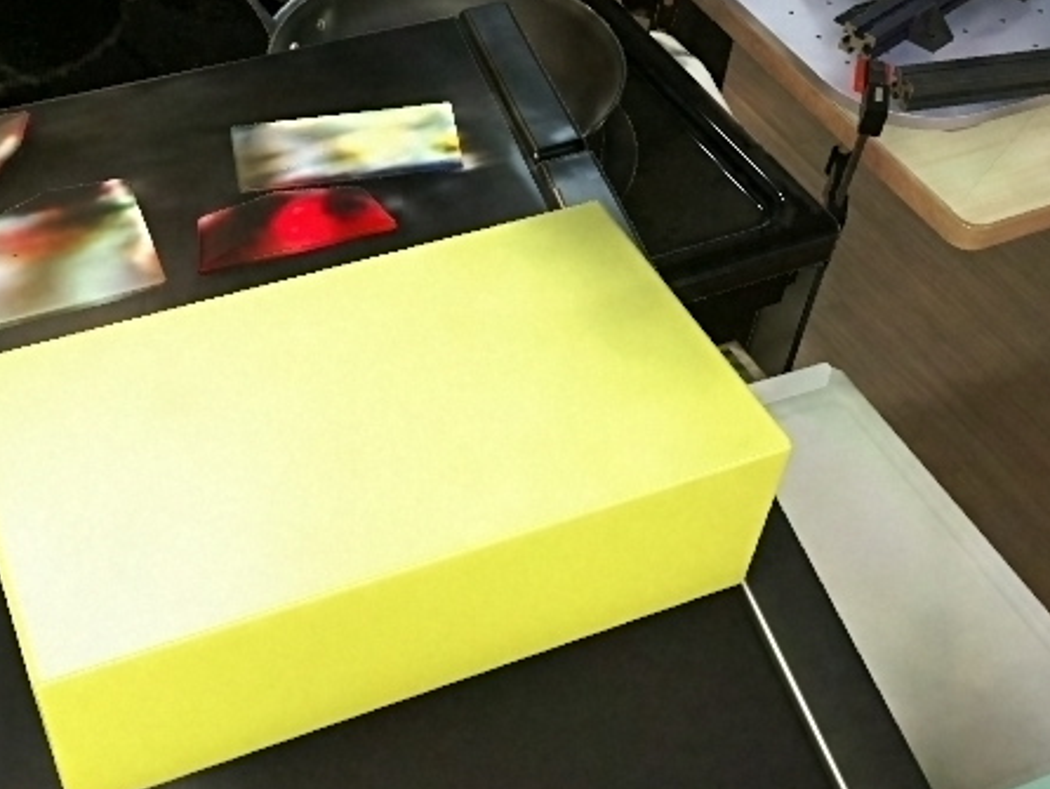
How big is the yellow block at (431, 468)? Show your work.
Physical size: about 17.1 cm
Endpoints: (5, 591), (743, 379)
Size in pixels = sqrt((743 - 5)^2 + (591 - 379)^2) = 768 px
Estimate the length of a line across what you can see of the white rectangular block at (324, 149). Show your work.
Physical size: about 7.5 cm
Endpoints: (235, 160), (456, 135)
Size in pixels = sqrt((456 - 235)^2 + (160 - 135)^2) = 222 px
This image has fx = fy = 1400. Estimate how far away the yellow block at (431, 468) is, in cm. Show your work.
Distance from the camera = focal length * physical size / size in pixels = 1400 * 17.1 / 768 = 31.2 cm
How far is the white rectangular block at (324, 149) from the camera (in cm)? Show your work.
Distance from the camera = focal length * physical size / size in pixels = 1400 * 7.5 / 222 = 47.3 cm
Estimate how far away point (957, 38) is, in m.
1.171
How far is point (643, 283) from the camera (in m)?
0.346
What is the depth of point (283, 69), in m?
0.504
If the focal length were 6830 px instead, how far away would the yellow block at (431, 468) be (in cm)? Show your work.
Distance from the camera = focal length * physical size / size in pixels = 6830 * 17.1 / 768 = 152.1 cm
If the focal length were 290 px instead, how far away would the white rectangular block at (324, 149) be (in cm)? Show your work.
Distance from the camera = focal length * physical size / size in pixels = 290 * 7.5 / 222 = 9.8 cm
